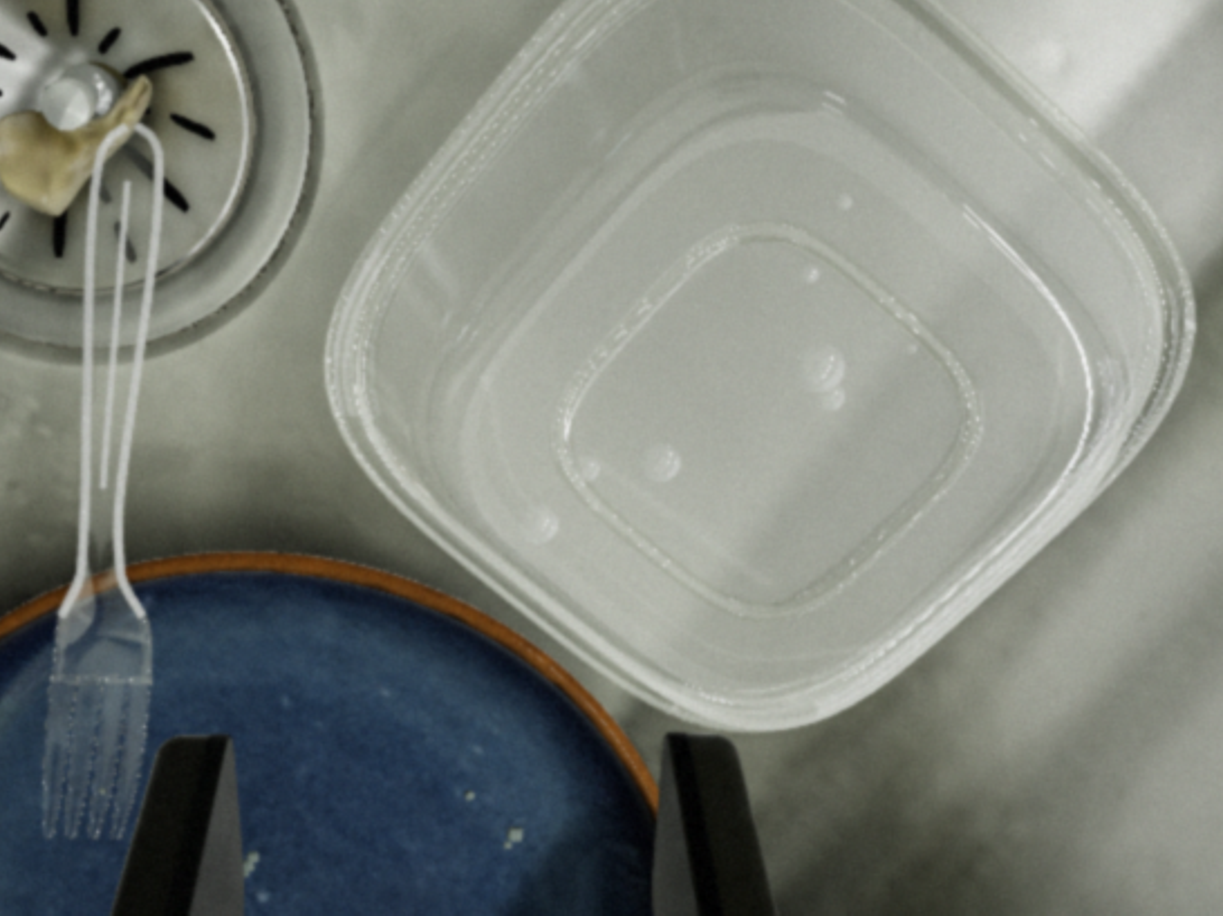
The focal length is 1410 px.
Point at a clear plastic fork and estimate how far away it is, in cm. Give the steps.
Location: (97, 664)
Edges: (89, 837), (140, 123)
Size in pixels = sqrt((140 - 89)^2 + (837 - 123)^2) = 716 px
Physical size ≈ 16.8 cm
Depth = focal length * physical size / size in pixels = 1410 * 16.8 / 716 = 33.1 cm
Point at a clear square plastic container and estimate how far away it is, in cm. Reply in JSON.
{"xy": [729, 227], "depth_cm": 26.4}
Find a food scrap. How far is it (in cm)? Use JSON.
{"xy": [50, 160], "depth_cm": 34.7}
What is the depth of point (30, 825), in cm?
37.2
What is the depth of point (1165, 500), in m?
0.325
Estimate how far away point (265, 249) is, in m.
0.338
